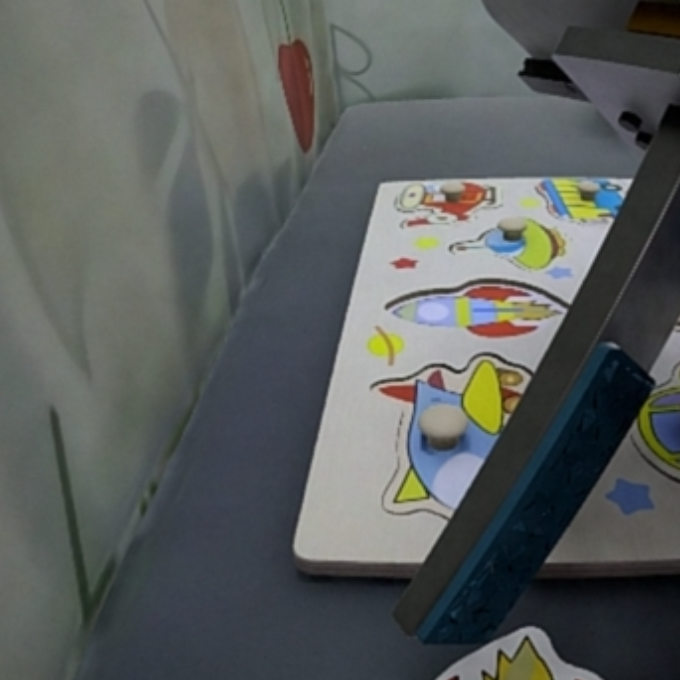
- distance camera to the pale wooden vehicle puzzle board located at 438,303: 9.9 inches.
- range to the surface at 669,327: 3.7 inches.
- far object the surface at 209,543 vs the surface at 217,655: The surface at 209,543.
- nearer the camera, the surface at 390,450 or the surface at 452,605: The surface at 452,605.
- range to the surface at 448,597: 3.6 inches.
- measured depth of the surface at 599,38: 3.5 inches.
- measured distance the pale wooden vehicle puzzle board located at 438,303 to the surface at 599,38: 6.5 inches.
